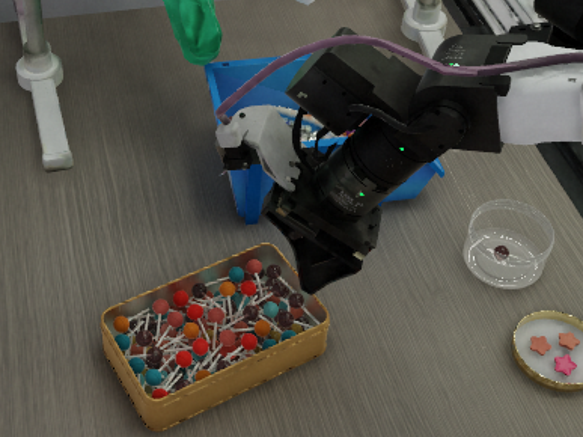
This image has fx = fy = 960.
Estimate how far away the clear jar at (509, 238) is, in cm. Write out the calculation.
Actual span ≈ 9.5 cm
Edges: (494, 285), (522, 201)
Span in the image = √((522 - 494)² + (285 - 201)²) = 89 px
Distance = focal length · actual span / span in the image = 960 · 9.5 / 89 = 102.5 cm
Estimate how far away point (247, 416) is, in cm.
87.4
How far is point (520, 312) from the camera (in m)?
0.958
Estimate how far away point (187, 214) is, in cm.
105.9
